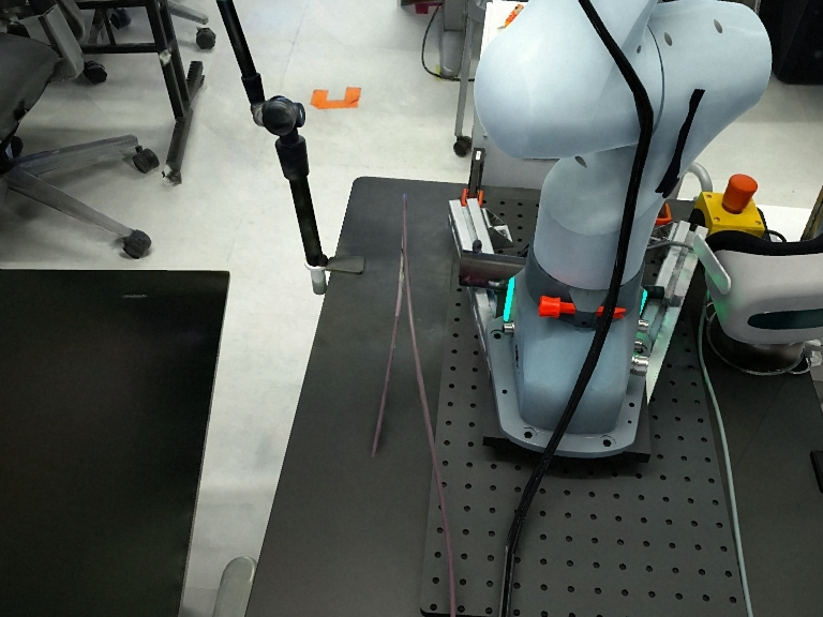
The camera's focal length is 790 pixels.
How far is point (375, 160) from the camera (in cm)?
235.6
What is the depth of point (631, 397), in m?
0.831
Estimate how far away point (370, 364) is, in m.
0.922
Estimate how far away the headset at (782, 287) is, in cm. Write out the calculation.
Physical size ≈ 11.7 cm
Endpoints: (780, 242), (785, 343)
Apparent size = sqrt((785 - 780)^2 + (343 - 242)^2) = 101 px
Depth = focal length * physical size / apparent size = 790 * 11.7 / 101 = 91.5 cm
